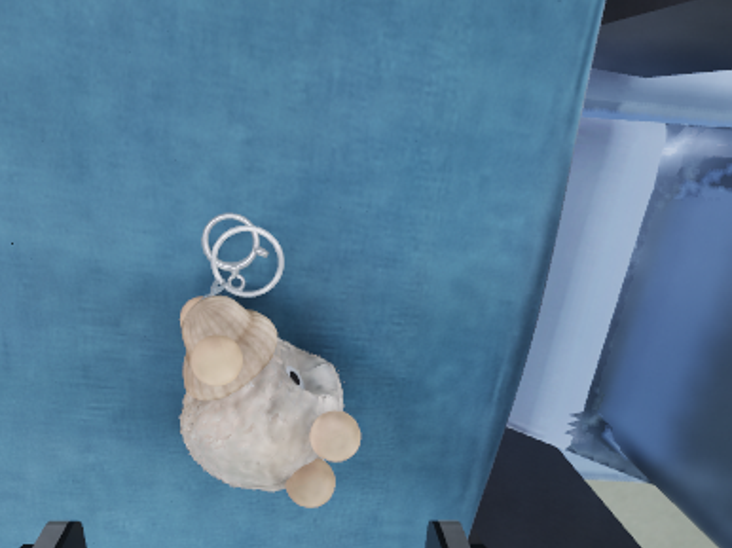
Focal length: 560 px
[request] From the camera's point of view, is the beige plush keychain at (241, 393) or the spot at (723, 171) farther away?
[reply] the spot at (723, 171)
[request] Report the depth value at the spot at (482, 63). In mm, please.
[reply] 219 mm
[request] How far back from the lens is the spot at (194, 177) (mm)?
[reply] 212 mm
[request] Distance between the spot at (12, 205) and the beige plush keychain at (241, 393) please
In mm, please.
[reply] 118 mm
